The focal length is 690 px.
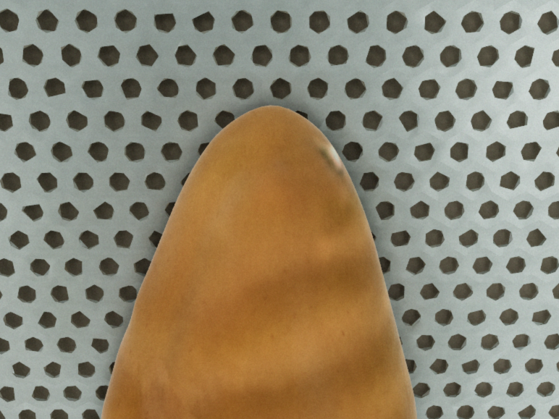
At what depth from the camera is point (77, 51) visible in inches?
5.95

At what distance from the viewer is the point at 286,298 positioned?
0.129m

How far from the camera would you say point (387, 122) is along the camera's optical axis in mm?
155

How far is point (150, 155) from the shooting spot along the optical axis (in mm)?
156

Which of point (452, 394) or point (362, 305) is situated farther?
point (452, 394)

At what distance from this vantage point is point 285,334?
0.130 meters

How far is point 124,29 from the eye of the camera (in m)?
0.150

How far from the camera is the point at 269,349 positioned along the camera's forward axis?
13.0 centimetres

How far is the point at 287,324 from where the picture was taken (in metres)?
0.129

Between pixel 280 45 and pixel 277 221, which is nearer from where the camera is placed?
pixel 277 221

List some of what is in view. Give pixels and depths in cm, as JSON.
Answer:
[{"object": "silver perforated tray", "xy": [267, 37], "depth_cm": 14.9}, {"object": "brown bread", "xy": [192, 407], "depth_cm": 13.3}]

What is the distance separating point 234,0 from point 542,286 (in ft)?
0.324

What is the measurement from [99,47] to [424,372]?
4.34 inches

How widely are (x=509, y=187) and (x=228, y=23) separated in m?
0.075

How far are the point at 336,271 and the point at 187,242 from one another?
0.096ft

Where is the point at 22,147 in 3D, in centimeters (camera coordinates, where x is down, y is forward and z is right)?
(-1.4, 15.8, -5.8)

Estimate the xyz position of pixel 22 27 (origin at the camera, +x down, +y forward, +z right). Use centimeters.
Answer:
(-3.8, 14.7, -5.4)

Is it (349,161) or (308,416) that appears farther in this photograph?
(349,161)
